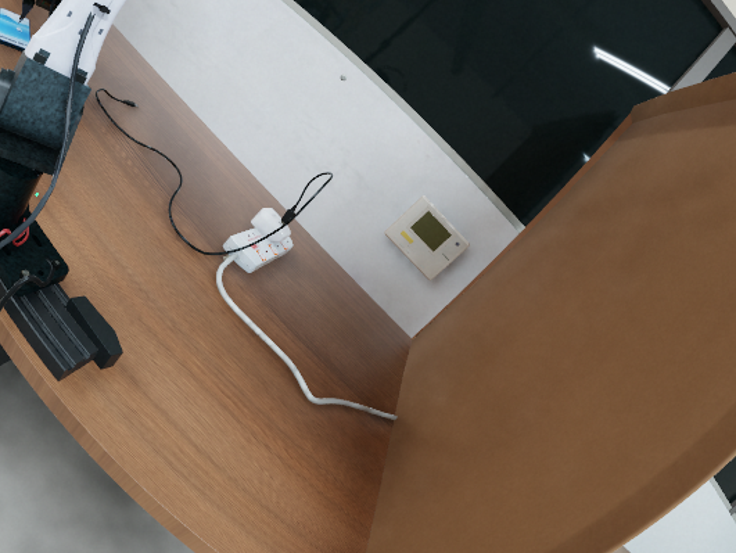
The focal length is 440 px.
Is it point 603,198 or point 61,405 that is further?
point 603,198

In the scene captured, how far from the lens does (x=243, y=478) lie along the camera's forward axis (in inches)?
15.67

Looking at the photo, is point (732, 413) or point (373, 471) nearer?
point (732, 413)

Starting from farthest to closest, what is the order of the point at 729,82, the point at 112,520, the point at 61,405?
the point at 112,520
the point at 729,82
the point at 61,405

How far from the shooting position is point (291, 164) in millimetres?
1025

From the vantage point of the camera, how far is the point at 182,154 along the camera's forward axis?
0.802 m

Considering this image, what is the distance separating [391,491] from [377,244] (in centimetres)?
63.2

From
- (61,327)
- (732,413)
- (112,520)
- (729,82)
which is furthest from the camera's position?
(112,520)

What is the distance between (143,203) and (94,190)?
8.7 centimetres

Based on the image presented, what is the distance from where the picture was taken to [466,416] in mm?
530

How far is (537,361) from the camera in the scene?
491mm

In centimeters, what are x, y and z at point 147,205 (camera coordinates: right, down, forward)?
(-32.6, -10.1, 59.2)

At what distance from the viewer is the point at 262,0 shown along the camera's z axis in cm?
92.5

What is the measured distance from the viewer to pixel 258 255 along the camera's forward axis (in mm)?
712

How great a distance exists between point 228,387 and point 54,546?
73.5cm

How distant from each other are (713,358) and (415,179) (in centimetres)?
80.6

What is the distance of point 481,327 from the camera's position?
0.732 m

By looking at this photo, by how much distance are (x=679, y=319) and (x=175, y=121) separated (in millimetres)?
984

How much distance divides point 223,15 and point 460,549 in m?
1.177

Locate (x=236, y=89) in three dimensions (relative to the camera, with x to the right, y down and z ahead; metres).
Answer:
(-0.327, -0.461, 0.994)

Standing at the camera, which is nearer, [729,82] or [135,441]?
[135,441]

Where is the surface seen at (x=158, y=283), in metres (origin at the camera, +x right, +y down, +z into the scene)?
(-0.257, 0.011, 0.504)

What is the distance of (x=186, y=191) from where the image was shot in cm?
71.6
